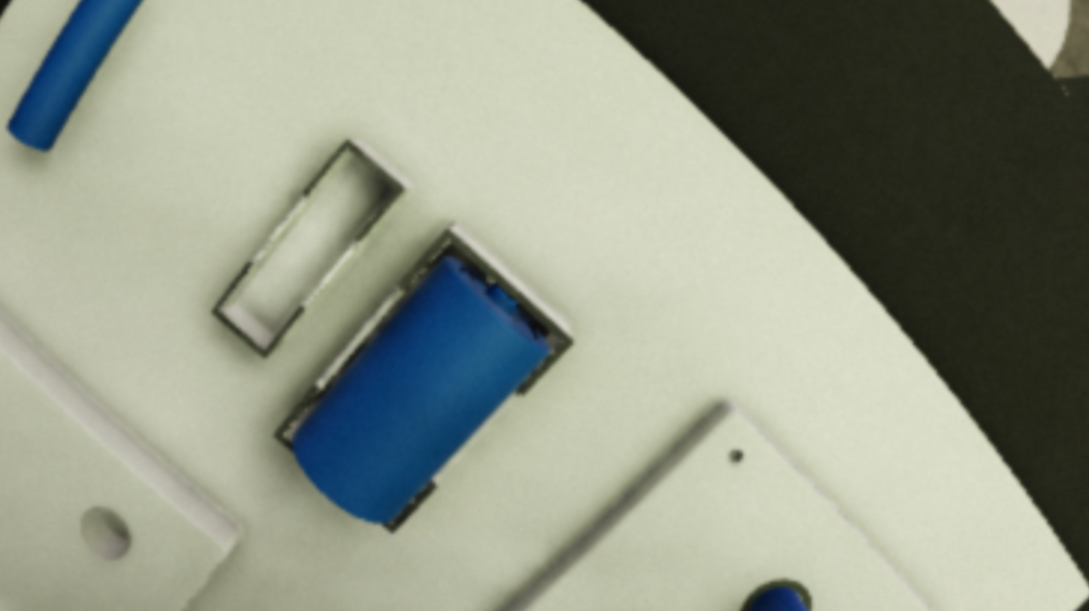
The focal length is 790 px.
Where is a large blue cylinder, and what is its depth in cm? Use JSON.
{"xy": [469, 341], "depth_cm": 16.6}
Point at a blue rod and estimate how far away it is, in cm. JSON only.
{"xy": [99, 4], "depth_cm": 15.9}
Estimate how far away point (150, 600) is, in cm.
20.9
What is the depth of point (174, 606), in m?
0.209
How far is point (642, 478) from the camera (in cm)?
21.0
